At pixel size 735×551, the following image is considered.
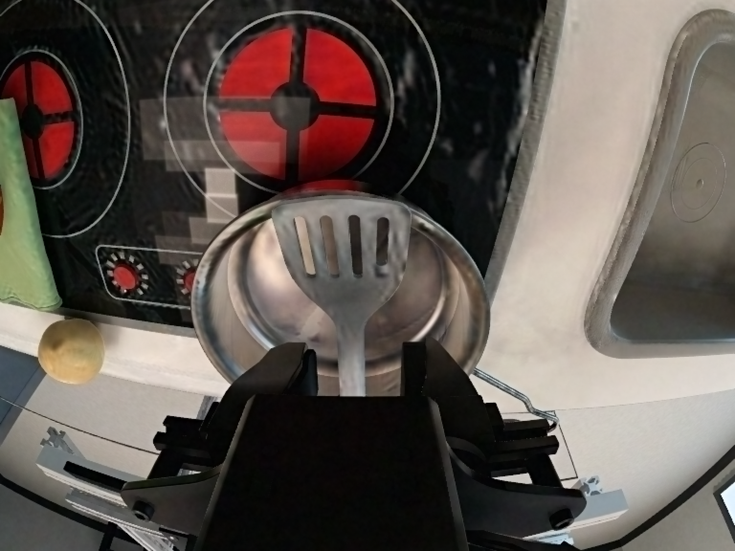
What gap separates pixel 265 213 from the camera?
95mm

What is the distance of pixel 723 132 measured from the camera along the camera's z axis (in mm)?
165

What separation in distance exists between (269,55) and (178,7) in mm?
36

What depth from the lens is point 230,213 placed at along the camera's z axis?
12.8 cm

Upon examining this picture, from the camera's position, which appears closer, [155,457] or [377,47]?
[377,47]

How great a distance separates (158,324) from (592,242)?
19.5 cm

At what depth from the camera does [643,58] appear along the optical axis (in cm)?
9.6

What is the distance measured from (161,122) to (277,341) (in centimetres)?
9.9

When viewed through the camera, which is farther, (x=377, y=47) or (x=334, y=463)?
(x=377, y=47)

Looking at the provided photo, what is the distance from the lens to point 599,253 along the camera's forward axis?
0.462ft

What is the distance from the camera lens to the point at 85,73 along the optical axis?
9.6cm

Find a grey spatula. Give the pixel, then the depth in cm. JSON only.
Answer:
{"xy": [349, 311], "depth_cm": 12.0}

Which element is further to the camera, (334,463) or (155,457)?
(155,457)

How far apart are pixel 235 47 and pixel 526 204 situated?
113mm

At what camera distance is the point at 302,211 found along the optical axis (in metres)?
0.092

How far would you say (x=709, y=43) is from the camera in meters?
0.084

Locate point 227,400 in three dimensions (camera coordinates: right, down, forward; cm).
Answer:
(-3.3, 2.9, 8.1)

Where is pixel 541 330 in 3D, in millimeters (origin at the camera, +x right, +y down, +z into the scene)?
(81, 26, 164)

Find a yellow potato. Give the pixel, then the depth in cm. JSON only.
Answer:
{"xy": [73, 360], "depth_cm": 13.9}
